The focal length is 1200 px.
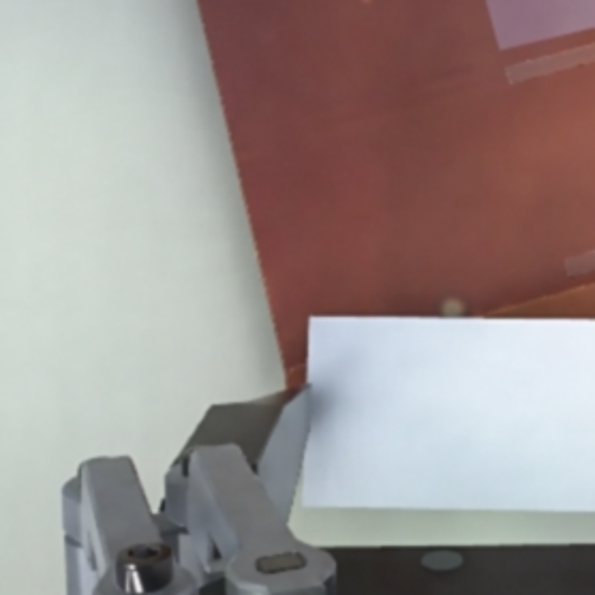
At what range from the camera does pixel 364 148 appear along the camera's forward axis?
0.878 feet

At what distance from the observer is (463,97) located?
266mm

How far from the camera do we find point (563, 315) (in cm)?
25.4

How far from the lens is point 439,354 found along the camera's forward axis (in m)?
0.230

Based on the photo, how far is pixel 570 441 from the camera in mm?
225

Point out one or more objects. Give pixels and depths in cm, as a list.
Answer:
- white strip [379, 377]: 23.1 cm

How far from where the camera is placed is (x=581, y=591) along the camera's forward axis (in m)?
0.130

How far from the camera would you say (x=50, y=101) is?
0.293 m

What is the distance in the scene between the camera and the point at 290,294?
266 millimetres
